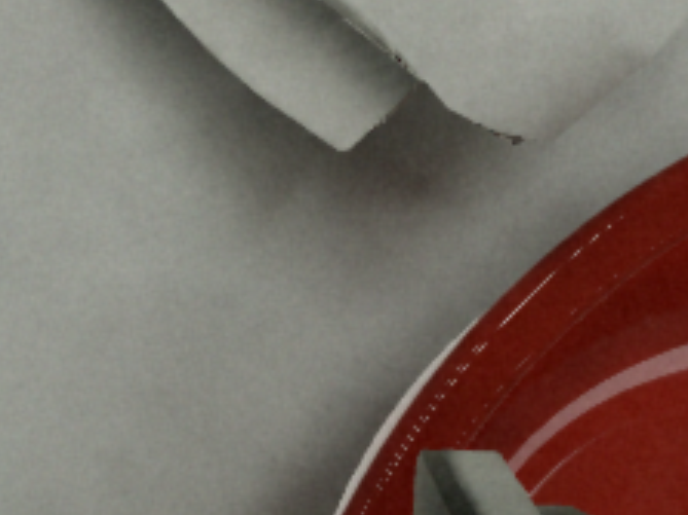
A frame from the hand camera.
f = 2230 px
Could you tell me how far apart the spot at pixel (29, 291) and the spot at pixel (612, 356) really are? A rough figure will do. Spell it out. three inches
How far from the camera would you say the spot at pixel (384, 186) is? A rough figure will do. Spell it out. eleven inches
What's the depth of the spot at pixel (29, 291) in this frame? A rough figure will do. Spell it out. eleven inches
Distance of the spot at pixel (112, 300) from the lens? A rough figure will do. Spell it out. eleven inches
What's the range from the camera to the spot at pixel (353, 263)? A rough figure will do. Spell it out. twelve inches
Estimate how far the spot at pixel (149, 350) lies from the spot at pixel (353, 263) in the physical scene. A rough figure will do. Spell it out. one inch
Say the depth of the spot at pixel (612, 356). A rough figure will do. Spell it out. twelve inches
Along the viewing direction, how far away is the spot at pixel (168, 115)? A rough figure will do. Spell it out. eleven inches
